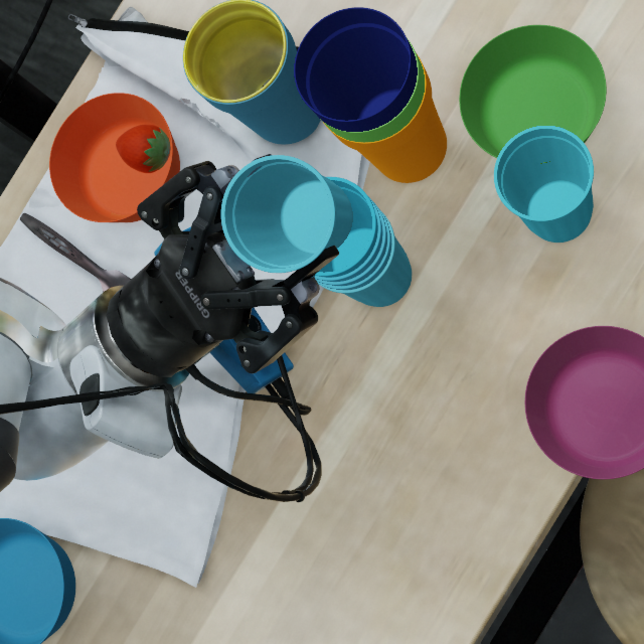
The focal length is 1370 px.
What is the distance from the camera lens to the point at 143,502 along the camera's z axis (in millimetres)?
1198

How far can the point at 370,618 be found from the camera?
3.698 feet

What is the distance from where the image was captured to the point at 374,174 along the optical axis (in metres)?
1.196

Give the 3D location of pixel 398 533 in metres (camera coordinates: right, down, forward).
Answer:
(0.064, 0.175, 1.134)

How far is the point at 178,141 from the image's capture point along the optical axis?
4.108 ft

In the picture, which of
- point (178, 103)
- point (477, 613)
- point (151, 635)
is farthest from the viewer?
point (178, 103)

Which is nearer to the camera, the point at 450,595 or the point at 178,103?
the point at 450,595

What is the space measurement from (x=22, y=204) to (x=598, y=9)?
1.813 ft

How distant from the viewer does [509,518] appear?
3.645 ft

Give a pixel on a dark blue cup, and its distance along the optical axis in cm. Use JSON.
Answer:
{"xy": [377, 78], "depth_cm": 112.3}

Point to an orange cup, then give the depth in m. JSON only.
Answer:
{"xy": [429, 139], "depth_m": 1.109}

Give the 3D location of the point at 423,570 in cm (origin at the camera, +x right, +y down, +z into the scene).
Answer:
(8.3, 20.3, 112.3)

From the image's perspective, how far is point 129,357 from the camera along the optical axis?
3.136 ft

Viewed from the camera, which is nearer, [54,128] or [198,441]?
[198,441]

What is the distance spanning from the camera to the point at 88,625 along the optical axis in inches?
47.00

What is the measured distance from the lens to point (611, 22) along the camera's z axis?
1.162 m

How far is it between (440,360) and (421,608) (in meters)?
0.204

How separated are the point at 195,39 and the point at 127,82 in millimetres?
189

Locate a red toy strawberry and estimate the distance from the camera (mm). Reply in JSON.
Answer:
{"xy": [144, 142], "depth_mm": 1210}

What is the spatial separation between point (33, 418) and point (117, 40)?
42.1cm
